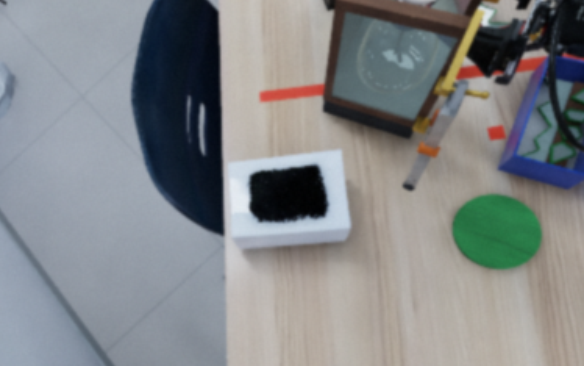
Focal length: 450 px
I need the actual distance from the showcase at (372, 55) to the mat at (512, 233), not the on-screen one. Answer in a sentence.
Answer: That's roughly 12.3 inches.
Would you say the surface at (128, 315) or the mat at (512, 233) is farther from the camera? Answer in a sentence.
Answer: The surface at (128, 315) sits farther back.
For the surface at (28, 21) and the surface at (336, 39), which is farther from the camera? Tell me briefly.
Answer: Probably the surface at (28, 21).
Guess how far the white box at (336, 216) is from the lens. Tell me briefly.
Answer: Depth: 24.7 inches.
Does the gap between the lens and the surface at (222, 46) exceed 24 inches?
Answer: Yes.
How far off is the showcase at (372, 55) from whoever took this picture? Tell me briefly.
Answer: 23.7 inches from the camera.
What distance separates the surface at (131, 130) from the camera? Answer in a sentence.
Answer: I'd estimate 61.3 inches.
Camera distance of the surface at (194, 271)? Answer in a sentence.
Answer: I'd estimate 54.6 inches.
